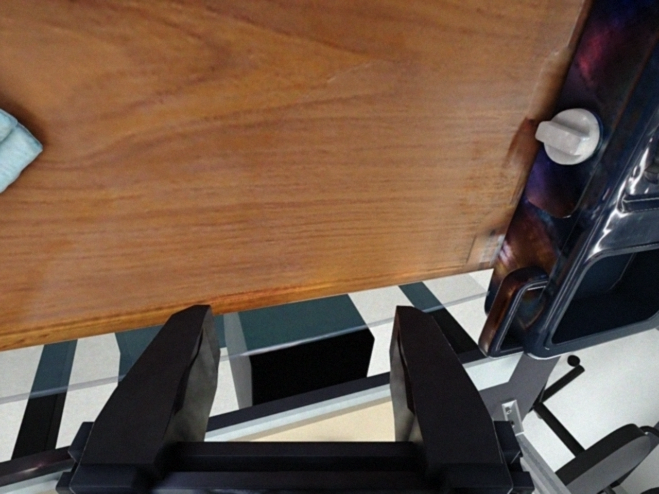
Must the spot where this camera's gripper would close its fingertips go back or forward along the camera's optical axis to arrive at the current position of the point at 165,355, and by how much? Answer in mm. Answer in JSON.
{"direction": "back", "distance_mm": 23}

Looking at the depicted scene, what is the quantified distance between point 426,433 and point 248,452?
0.127 feet

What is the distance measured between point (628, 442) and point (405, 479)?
1.915m

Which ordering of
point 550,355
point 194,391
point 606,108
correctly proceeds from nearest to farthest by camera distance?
point 194,391 → point 606,108 → point 550,355

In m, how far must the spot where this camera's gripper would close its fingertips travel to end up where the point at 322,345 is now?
0.408

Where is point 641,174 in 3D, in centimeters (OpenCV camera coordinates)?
(16.0, -3.7, 20.3)

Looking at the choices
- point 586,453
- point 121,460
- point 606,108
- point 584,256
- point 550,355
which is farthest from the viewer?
point 586,453

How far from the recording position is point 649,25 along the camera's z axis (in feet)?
0.534

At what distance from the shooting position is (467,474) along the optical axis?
0.077 m

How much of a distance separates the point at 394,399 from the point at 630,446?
196.4 centimetres

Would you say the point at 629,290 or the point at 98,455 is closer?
the point at 98,455

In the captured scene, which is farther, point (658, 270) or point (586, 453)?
point (586, 453)

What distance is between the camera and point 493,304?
0.787 feet

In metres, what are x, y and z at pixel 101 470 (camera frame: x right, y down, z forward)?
(-0.045, 0.044, 0.078)

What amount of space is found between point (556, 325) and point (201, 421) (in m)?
0.227

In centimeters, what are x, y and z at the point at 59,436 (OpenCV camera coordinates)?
(-76.5, 53.7, 112.0)

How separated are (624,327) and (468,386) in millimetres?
268

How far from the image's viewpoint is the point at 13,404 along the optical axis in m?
1.008

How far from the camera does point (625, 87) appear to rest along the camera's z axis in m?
0.174

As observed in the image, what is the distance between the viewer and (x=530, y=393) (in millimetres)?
422

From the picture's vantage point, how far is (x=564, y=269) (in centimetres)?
22.1

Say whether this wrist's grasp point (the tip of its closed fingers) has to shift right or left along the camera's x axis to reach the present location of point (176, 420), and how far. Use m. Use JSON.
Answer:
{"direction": "left", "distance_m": 0.027}

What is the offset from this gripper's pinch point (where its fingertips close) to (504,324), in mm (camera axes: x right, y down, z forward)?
(113, 22, 116)

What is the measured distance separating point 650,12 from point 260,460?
0.219 m

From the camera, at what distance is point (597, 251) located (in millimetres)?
220

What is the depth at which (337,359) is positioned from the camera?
531 mm

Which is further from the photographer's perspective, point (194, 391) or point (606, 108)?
point (606, 108)
